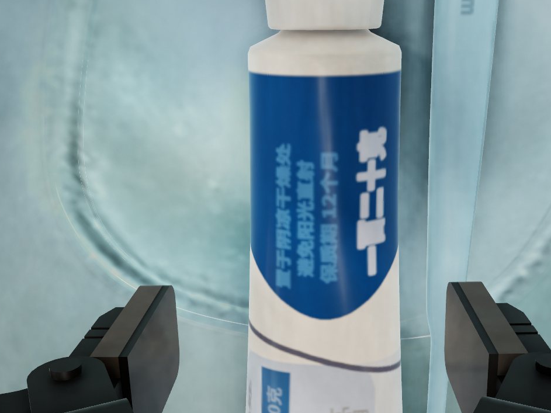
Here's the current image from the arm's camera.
Please identify which of point (547, 314) and point (53, 376) is nearest the camera. Reply in plain English.
=> Weighing point (547, 314) against point (53, 376) for camera distance, the nearer is point (53, 376).
Please identify which of point (177, 344) and point (491, 235) is nearest the camera. Reply in plain English.
=> Weighing point (177, 344) against point (491, 235) for camera distance, the nearer is point (177, 344).
Please identify which of point (393, 395) and point (145, 167) is nearest the camera. Reply in plain English.
=> Weighing point (393, 395) against point (145, 167) for camera distance, the nearer is point (393, 395).
distance camera point (96, 13)
[centimetres] Reply in plain English.
=> Point (96, 13) sits 18.7 centimeters from the camera.
